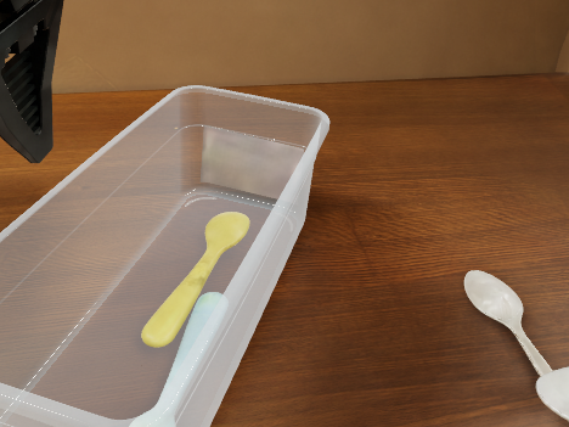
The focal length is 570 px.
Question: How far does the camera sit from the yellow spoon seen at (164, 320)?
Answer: ~38.2 centimetres

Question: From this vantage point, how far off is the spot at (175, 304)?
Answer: ~39.5 centimetres

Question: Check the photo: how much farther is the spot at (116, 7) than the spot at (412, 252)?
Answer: ~15.8 centimetres

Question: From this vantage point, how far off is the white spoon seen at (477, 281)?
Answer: ~44.4 centimetres

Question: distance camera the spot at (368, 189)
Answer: ~55.9 centimetres

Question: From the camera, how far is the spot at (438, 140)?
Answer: ~65.6 centimetres

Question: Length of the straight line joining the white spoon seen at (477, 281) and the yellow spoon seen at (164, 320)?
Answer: ~23.8 centimetres

